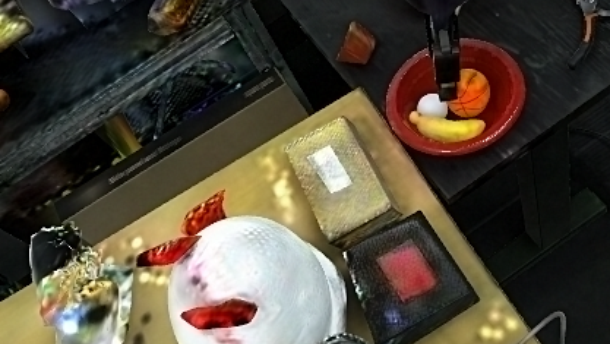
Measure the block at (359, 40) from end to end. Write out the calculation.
True size ~ 5.2 cm
Edges: (351, 62), (365, 29)
Size in pixels = sqrt((365 - 351)**2 + (62 - 29)**2) = 36 px
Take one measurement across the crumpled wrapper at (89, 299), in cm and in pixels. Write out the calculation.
True size ~ 11.6 cm
Edges: (39, 310), (131, 290)
Size in pixels = sqrt((131 - 39)**2 + (310 - 290)**2) = 94 px
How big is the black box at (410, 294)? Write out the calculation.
True size ~ 12.2 cm
Edges: (373, 236), (433, 330)
Size in pixels = sqrt((433 - 373)**2 + (330 - 236)**2) = 112 px
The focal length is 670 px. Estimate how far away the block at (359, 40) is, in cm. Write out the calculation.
Distance = focal length * true size / size in pixels = 670 * 5.2 / 36 = 96.8 cm
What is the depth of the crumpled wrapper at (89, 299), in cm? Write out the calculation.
Distance = focal length * true size / size in pixels = 670 * 11.6 / 94 = 82.7 cm
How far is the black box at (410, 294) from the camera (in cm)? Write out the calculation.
Distance = focal length * true size / size in pixels = 670 * 12.2 / 112 = 73.0 cm
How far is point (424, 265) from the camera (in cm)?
71.7
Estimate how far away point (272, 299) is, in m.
0.601
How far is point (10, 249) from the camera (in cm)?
195.2
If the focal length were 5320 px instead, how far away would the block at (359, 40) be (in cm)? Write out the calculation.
Distance = focal length * true size / size in pixels = 5320 * 5.2 / 36 = 768.4 cm
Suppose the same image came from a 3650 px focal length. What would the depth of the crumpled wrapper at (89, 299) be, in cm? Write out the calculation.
Distance = focal length * true size / size in pixels = 3650 * 11.6 / 94 = 450.4 cm
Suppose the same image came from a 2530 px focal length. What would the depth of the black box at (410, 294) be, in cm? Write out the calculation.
Distance = focal length * true size / size in pixels = 2530 * 12.2 / 112 = 275.6 cm
